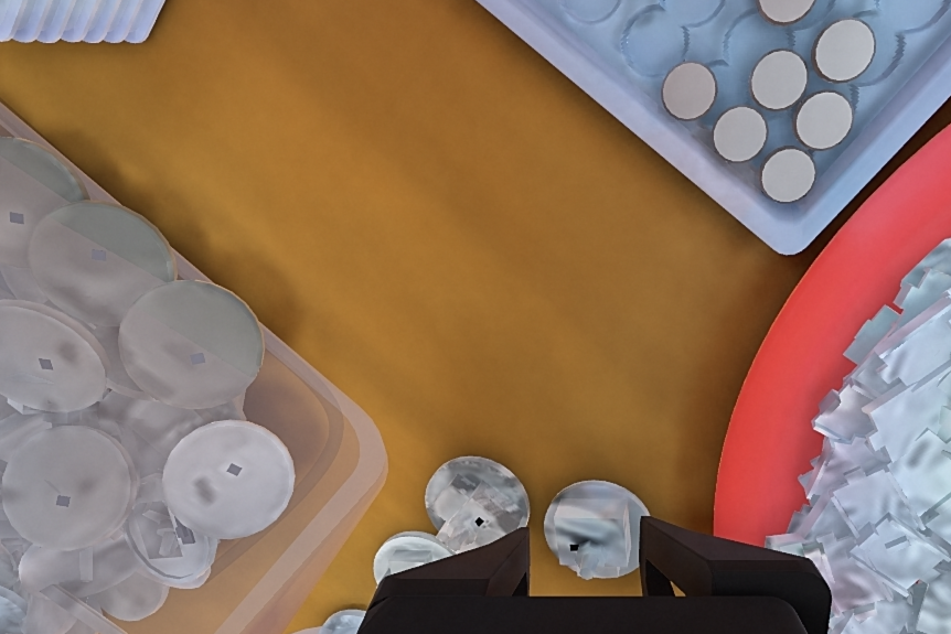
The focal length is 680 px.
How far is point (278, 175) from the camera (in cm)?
18.1
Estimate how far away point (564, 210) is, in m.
0.169
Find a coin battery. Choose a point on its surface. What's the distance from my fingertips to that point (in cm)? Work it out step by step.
Where the fingertips would meet: pixel (584, 543), depth ≈ 19.1 cm
Coin battery: pixel (692, 97), depth ≈ 13.5 cm
Ahead = object depth - fingertip depth = 13.5 - 19.1 = -5.6 cm
Right of the fingertips ≈ 2.0 cm
Down from the fingertips ≈ -10.1 cm
Straight-line distance = √(ahead² + right² + down²) = √((-5.6)² + 2.0² + (-10.1)²) = 11.7 cm
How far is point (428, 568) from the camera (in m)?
0.125
